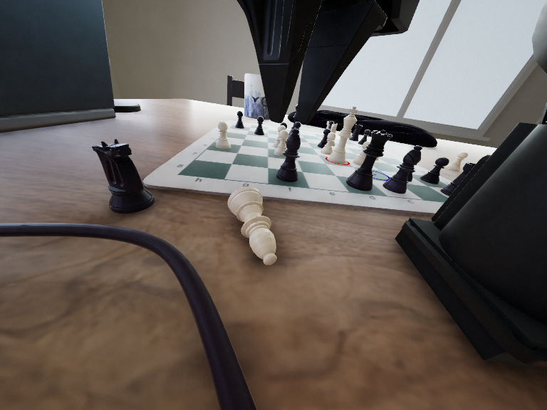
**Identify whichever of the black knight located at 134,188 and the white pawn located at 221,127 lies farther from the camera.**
The white pawn is the farther one.

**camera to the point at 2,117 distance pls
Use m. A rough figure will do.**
The depth is 0.17 m.

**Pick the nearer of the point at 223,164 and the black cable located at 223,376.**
The closer one is the black cable located at 223,376.

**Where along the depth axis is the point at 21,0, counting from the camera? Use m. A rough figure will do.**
The depth is 0.16 m.

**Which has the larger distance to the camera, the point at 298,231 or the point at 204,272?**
The point at 298,231, it's more distant.

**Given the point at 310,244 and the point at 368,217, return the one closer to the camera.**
The closer one is the point at 310,244.

